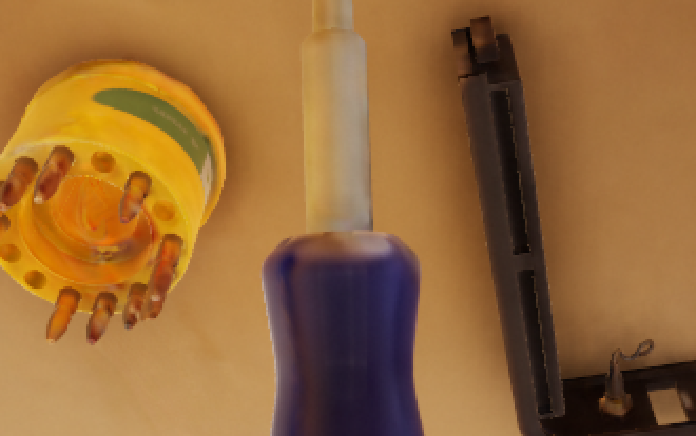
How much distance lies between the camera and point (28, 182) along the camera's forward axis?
17.9 cm

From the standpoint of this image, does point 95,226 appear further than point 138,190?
Yes

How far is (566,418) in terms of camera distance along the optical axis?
0.24m

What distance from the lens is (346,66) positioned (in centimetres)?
9.6

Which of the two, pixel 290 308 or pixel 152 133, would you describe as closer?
pixel 290 308

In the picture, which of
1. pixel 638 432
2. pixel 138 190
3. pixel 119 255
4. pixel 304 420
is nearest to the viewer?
pixel 304 420

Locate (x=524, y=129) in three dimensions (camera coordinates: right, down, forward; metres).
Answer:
(0.033, -0.017, 0.187)

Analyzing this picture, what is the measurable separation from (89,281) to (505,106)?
8.9cm

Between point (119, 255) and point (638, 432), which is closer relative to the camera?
point (119, 255)

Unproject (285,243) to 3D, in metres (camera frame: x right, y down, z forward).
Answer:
(-0.006, 0.002, 0.092)

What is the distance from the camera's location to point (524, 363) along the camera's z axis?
0.718 feet

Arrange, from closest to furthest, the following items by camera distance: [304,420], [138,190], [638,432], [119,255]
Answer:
[304,420], [138,190], [119,255], [638,432]

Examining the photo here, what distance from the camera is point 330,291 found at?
8.8 cm

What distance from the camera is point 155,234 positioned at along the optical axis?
191mm

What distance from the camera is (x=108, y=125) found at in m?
0.19

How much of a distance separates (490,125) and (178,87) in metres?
0.07

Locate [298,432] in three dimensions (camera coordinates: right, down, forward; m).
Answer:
(-0.004, 0.019, 0.087)

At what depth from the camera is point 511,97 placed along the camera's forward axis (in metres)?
0.18

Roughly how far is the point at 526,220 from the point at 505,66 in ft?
0.10

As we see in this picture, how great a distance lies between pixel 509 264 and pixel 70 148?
9.0 cm

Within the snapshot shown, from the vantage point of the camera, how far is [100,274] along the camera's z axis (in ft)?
0.66

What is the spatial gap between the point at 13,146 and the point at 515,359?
11.4cm

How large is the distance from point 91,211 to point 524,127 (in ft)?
0.30
